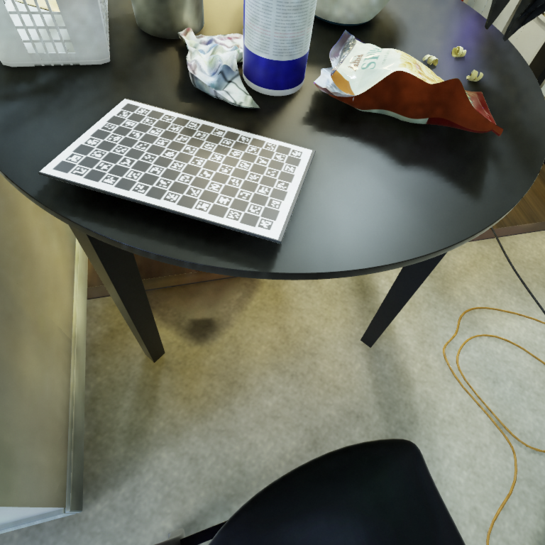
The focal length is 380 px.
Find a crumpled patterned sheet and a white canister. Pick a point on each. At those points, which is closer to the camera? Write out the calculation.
Crumpled patterned sheet: pixel (211, 76), depth ≈ 62.5 cm
White canister: pixel (277, 23), depth ≈ 54.4 cm
Comparison: 54.4 < 62.5
Closer to the camera: white canister
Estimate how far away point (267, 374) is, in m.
1.16
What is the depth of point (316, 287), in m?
1.34
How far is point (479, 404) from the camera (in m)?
1.18
